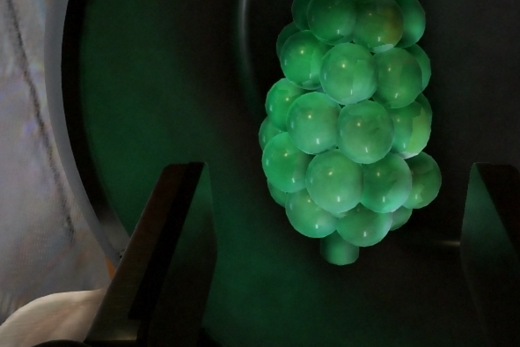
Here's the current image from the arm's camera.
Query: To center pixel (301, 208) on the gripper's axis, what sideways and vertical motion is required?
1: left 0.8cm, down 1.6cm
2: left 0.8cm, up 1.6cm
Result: 1: left 0.8cm, down 1.6cm
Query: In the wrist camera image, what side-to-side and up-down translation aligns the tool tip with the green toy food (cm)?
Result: Right 0.5cm, up 0.8cm.
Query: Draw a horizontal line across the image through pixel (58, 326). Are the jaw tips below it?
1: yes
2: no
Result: 2: no
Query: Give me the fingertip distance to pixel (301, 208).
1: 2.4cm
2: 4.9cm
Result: 1: 2.4cm
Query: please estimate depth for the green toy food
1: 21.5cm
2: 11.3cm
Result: 2: 11.3cm
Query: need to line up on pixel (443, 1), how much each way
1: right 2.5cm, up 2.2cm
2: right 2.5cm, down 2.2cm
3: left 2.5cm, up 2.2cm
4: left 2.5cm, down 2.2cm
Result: 1: right 2.5cm, up 2.2cm
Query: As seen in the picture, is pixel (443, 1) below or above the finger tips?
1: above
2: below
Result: 1: above
